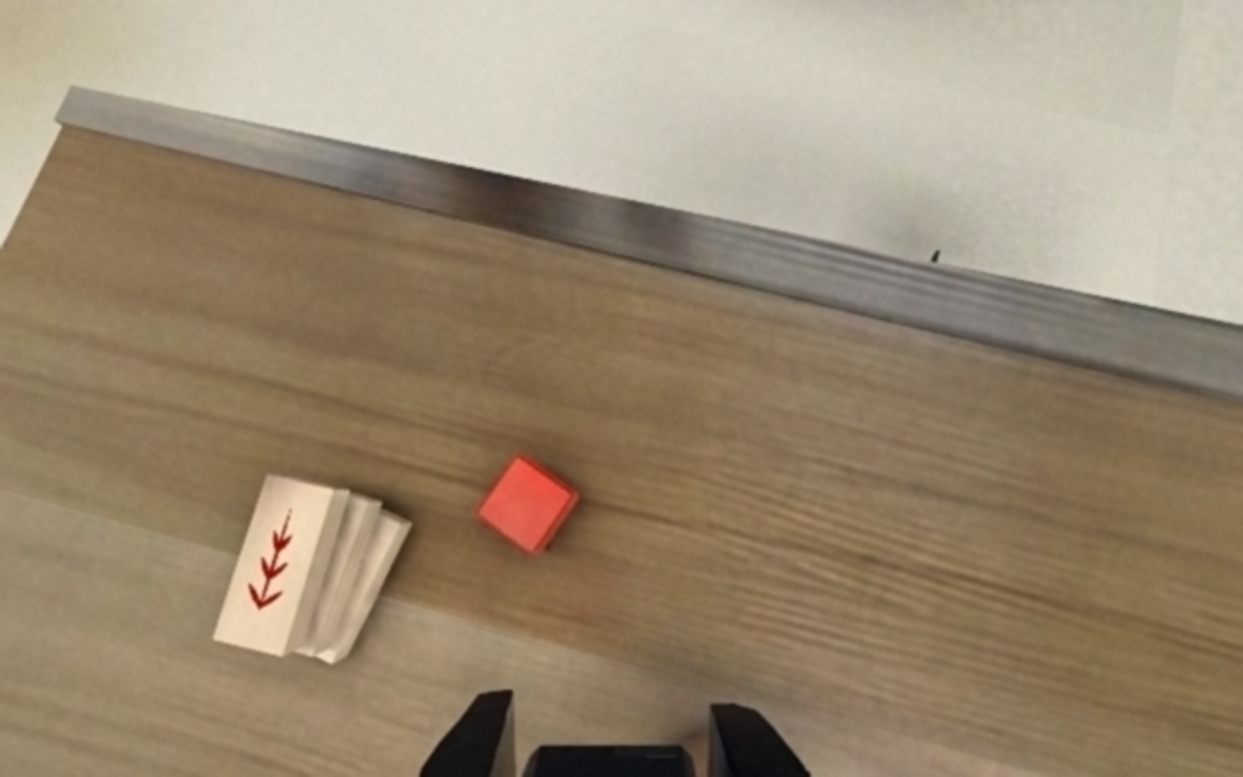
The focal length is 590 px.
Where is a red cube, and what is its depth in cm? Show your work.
Location: (540, 502)
Edge pixels: (505, 535), (549, 474)
Size in the image = √((549 - 505)² + (535 - 474)²) = 75 px
Real size ≈ 2.9 cm
Depth = focal length · real size / size in the image = 590 · 2.9 / 75 = 22.8 cm
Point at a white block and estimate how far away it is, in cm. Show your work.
Location: (272, 542)
Edge pixels: (255, 650), (306, 480)
Size in the image = √((306 - 255)² + (650 - 480)²) = 177 px
Real size ≈ 6.2 cm
Depth = focal length · real size / size in the image = 590 · 6.2 / 177 = 20.7 cm
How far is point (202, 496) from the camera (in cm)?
26.7
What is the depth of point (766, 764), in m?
0.134
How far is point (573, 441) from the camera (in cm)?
26.9
